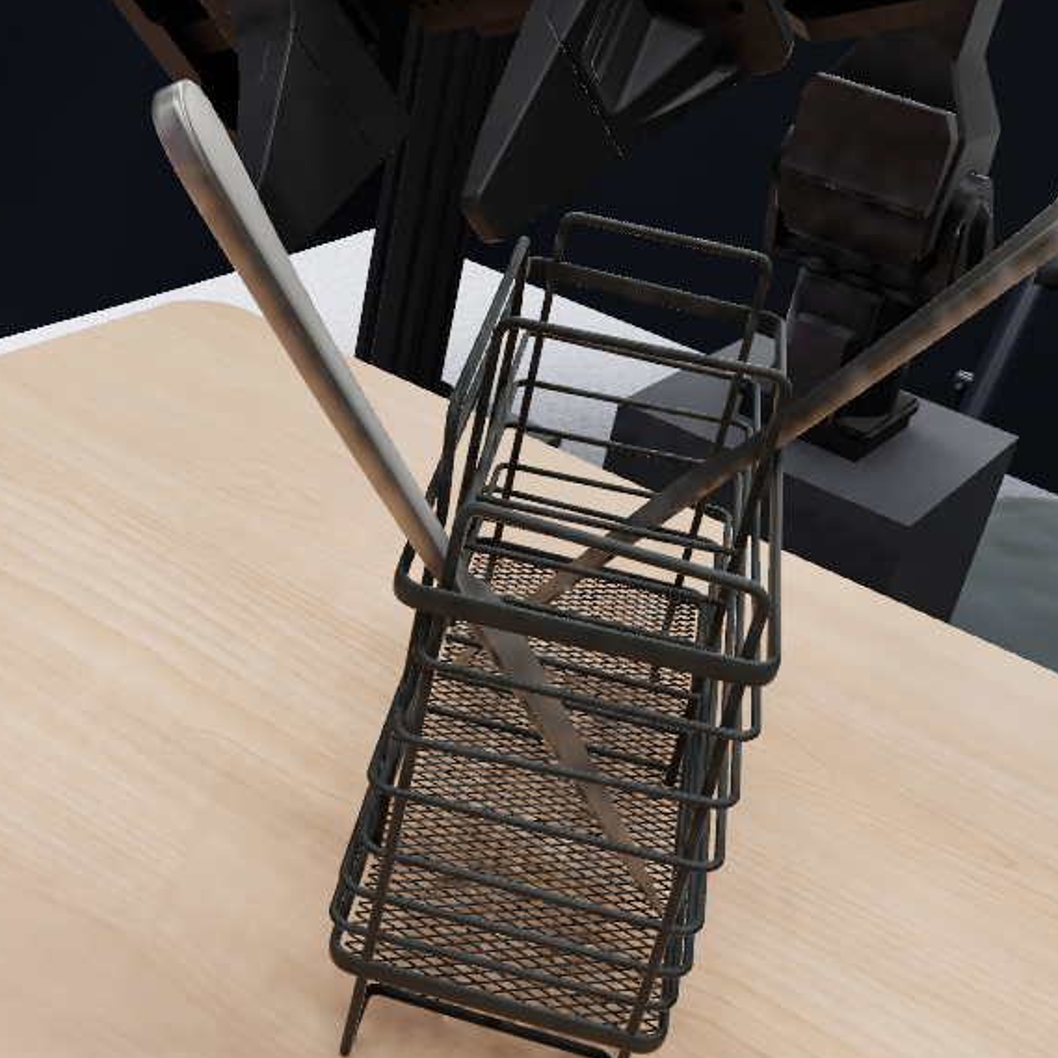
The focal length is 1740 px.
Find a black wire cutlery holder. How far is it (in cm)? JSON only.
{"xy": [696, 748], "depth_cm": 46.4}
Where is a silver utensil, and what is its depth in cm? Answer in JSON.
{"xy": [255, 242], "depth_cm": 30.0}
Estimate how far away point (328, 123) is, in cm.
36.7
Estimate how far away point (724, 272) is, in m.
1.970
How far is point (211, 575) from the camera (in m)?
0.580
